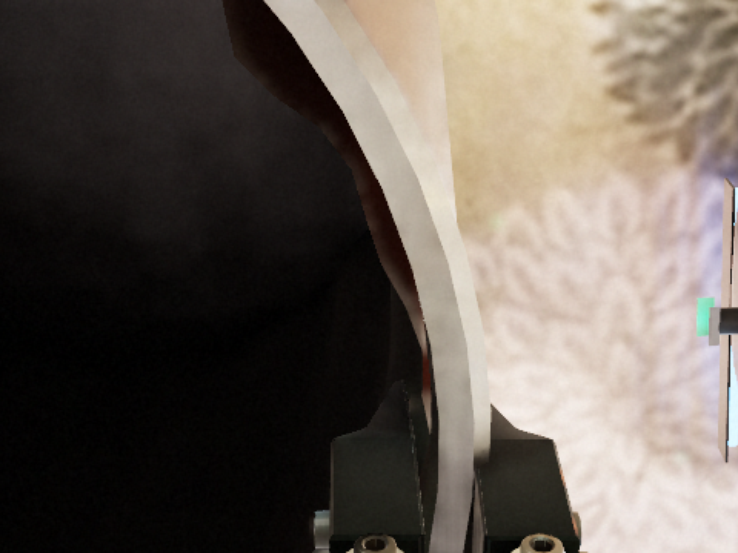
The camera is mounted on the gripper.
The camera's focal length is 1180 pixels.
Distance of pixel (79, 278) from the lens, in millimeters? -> ~409 mm
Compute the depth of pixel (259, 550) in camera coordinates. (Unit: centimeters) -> ~28.4 cm
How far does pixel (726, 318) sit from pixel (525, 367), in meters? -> ~0.307 m
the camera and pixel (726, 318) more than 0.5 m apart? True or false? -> true
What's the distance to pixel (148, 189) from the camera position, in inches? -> ~15.6 in
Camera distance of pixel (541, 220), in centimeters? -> ~129.1 cm
